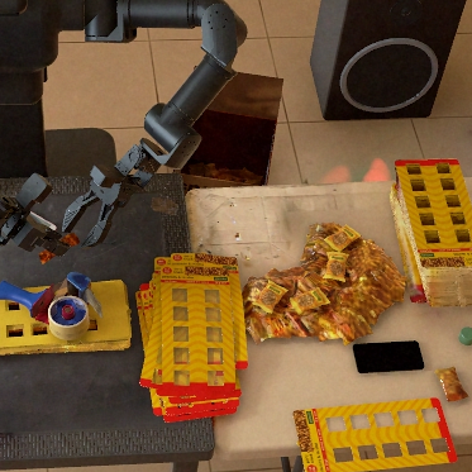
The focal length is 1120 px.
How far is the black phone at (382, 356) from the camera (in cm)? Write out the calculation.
Physical size ≈ 15.6 cm
Edge pixels: (354, 358), (421, 355)
Apparent size = √((421 - 354)² + (358 - 355)²) = 67 px
Depth = focal length × physical size / apparent size = 1120 × 15.6 / 67 = 260.8 cm
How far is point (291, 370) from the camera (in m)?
2.531
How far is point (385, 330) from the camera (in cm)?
261.0
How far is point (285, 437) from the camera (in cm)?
242.7
